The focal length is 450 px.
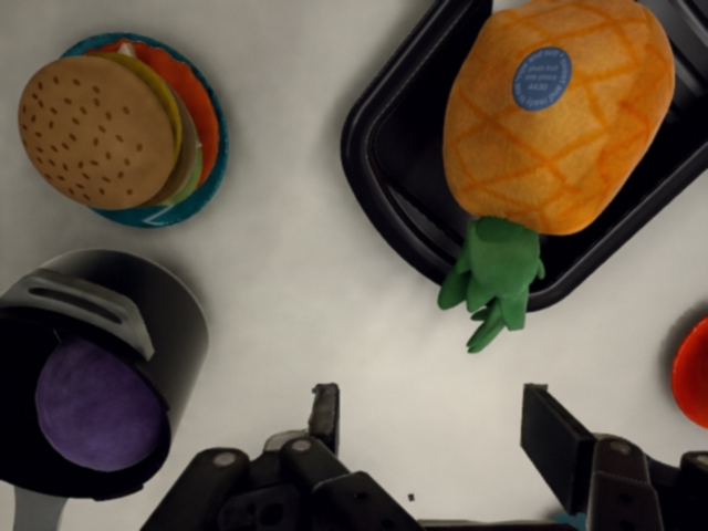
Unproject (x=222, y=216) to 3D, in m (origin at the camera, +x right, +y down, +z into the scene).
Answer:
(-0.077, -0.029, 0.262)

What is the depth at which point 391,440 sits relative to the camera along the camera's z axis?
31.3 centimetres

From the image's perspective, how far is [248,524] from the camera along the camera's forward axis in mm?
105

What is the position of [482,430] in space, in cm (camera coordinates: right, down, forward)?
(8.9, 11.4, 30.9)

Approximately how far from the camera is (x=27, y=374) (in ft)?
0.856

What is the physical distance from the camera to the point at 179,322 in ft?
0.771

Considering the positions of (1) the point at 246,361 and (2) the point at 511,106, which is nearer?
(2) the point at 511,106

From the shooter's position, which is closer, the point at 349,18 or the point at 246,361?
the point at 349,18

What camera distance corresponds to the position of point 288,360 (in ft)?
0.963

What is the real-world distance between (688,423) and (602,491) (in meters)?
0.284

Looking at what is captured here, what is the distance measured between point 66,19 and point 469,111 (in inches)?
8.26

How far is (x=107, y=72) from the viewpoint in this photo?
0.591ft

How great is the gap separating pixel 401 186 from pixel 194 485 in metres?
0.189

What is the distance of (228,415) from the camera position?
1.013 ft

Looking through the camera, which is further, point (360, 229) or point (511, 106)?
point (360, 229)

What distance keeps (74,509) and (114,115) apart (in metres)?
0.316

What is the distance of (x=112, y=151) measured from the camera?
0.184 m
